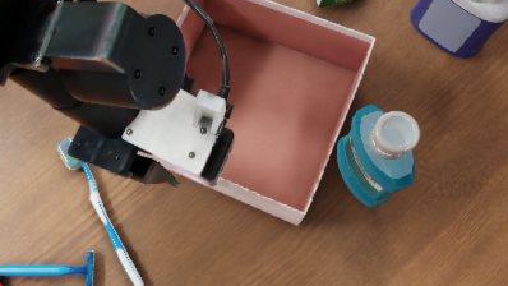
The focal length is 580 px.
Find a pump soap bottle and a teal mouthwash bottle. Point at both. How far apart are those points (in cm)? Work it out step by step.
Pump soap bottle: pixel (444, 30), depth ≈ 61.0 cm
Teal mouthwash bottle: pixel (381, 178), depth ≈ 49.3 cm
Gap in the image plane ≈ 18.0 cm
Depth gap = 61.0 − 49.3 = 11.7 cm
Straight-line distance = √(gap in the image plane² + depth gap²) = √(18.0² + 11.7²) = 21.5 cm
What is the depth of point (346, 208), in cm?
61.0
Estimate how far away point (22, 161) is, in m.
0.67
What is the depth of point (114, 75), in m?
0.33
